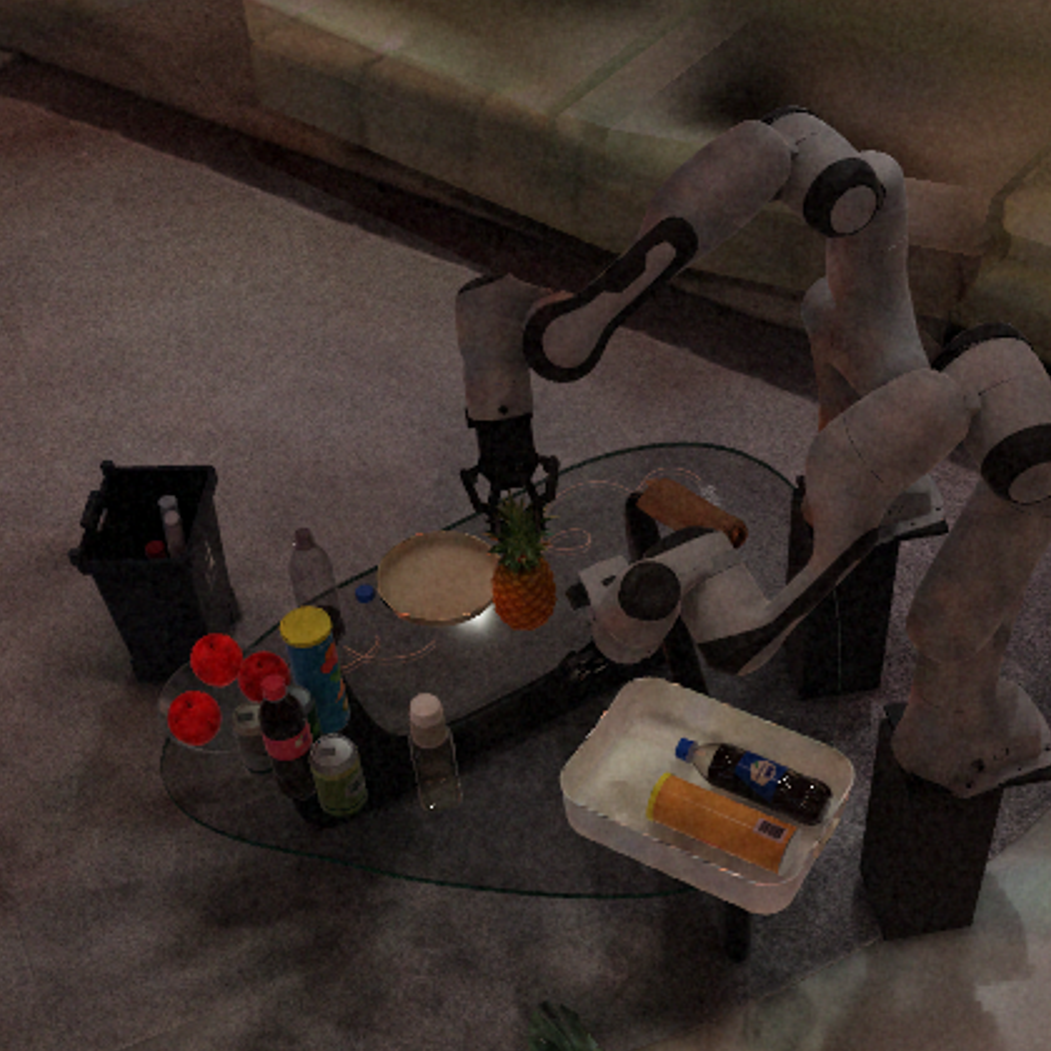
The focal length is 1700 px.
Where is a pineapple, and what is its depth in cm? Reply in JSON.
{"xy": [529, 611], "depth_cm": 237.9}
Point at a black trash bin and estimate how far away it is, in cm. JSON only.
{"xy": [128, 541], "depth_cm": 304.2}
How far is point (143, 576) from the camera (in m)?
2.861
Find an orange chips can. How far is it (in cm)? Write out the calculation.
Pixel: (714, 812)
Endpoints: (658, 795), (795, 854)
Apparent size = sqrt((795 - 658)^2 + (854 - 795)^2) = 149 px
True size ≈ 19.9 cm
Distance from the camera = focal length * true size / apparent size = 1700 * 19.9 / 149 = 227.0 cm
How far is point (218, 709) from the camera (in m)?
2.451
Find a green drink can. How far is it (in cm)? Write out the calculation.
Pixel: (344, 769)
Endpoints: (328, 735), (348, 815)
Apparent size = sqrt((348 - 328)^2 + (815 - 735)^2) = 82 px
True size ≈ 11.8 cm
Distance from the camera = focal length * true size / apparent size = 1700 * 11.8 / 82 = 244.6 cm
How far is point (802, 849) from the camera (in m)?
2.302
